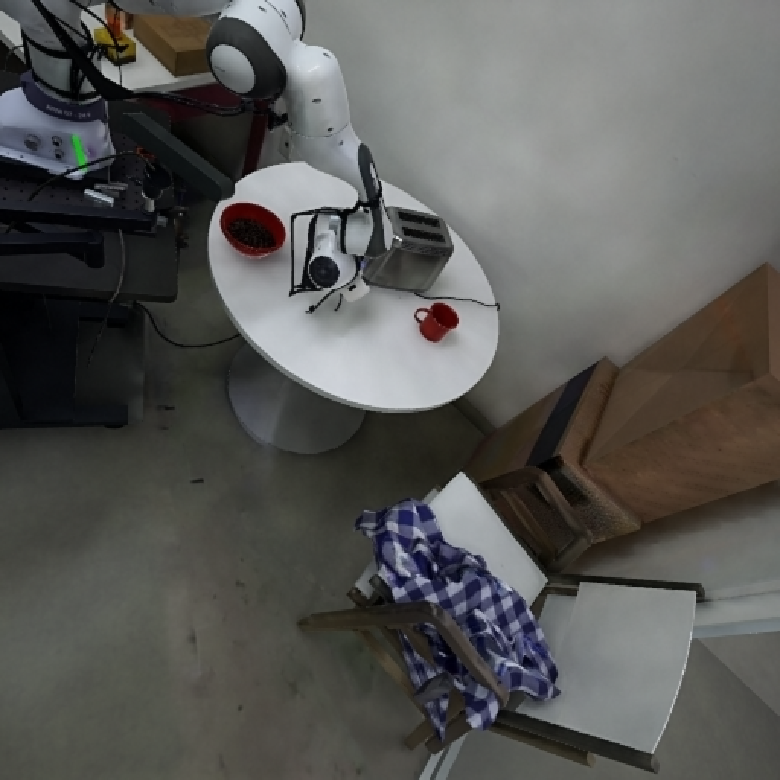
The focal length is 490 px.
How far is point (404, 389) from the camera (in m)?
1.300
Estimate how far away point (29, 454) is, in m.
1.519
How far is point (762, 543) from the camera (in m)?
1.162
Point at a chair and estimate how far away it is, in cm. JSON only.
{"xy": [602, 657], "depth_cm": 115.0}
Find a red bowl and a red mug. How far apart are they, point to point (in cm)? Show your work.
Red bowl: at (249, 212), depth ≈ 130.8 cm
Red mug: at (444, 322), depth ≈ 144.6 cm
Offset across the image ≈ 60.5 cm
Depth offset = 144.6 - 130.8 = 13.8 cm
Straight-line distance = √(offset across the image² + depth offset²) = √(60.5² + 13.8²) = 62.1 cm
